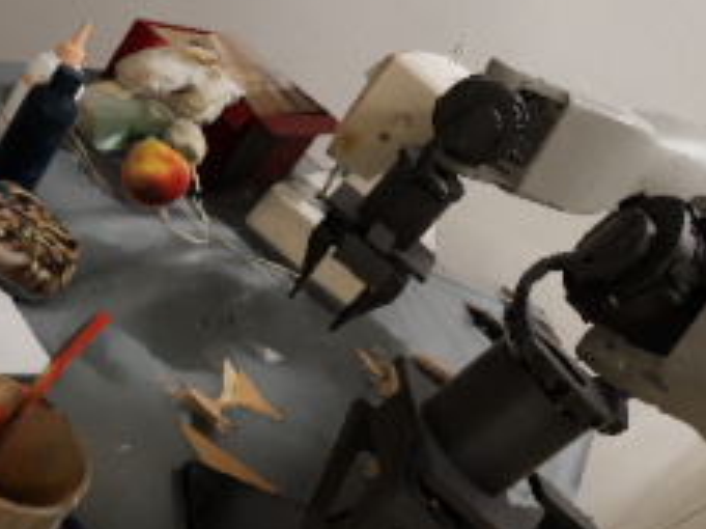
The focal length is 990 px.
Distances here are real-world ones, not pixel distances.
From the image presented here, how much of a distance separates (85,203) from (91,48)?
1.632m

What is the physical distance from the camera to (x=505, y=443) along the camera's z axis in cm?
46.3

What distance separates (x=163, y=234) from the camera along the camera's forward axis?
0.992 meters

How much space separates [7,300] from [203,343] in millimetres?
200

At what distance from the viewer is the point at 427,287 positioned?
1439 millimetres

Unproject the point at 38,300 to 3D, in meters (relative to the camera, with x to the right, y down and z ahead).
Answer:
(-0.242, 0.028, 0.739)

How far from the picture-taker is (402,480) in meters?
0.455

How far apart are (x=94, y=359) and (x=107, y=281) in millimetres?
124

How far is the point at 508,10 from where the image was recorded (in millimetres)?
2135

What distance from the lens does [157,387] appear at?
0.750m

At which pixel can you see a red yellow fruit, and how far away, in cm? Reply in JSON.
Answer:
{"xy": [157, 166], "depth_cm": 98.0}

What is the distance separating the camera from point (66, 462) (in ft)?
1.593

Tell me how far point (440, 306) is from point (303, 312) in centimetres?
38.0

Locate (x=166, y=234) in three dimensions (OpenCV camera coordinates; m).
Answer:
(-0.192, -0.030, 0.997)

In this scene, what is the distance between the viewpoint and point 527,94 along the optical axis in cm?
79.3
